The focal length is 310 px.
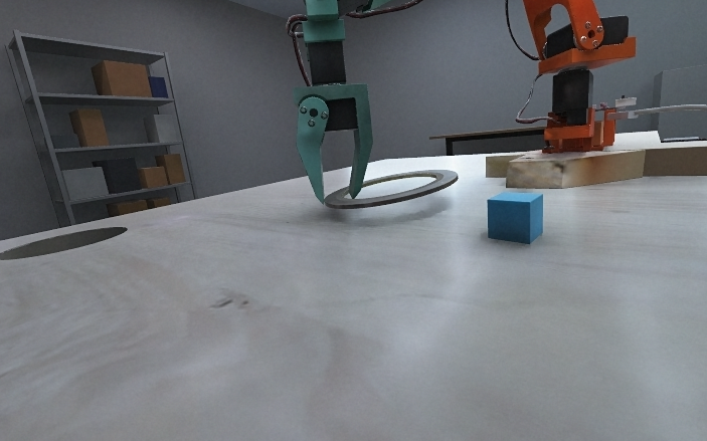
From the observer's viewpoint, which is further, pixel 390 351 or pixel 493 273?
pixel 493 273

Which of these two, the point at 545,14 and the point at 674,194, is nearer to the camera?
the point at 674,194

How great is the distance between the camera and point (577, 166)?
0.775ft

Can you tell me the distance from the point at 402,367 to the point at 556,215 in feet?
0.494

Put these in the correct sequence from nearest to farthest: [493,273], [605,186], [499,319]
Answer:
1. [499,319]
2. [493,273]
3. [605,186]

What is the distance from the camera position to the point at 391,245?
0.526 ft

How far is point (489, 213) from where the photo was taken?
14.8 cm

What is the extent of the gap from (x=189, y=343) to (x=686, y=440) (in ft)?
0.375

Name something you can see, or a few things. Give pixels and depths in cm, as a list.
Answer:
- grey ring (341, 202): 21.8 cm
- blue cube (525, 220): 13.7 cm

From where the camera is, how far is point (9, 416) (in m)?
0.080

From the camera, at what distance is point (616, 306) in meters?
0.089

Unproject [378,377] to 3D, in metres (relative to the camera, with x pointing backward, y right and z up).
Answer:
(-0.075, 0.006, -0.036)

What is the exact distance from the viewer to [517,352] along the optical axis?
77 millimetres

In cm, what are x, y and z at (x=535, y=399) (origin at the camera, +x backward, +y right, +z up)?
(-6.4, 3.7, -3.5)

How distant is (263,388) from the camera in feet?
0.253

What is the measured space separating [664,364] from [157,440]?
107 mm

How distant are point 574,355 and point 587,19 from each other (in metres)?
0.248

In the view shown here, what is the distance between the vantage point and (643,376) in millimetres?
65
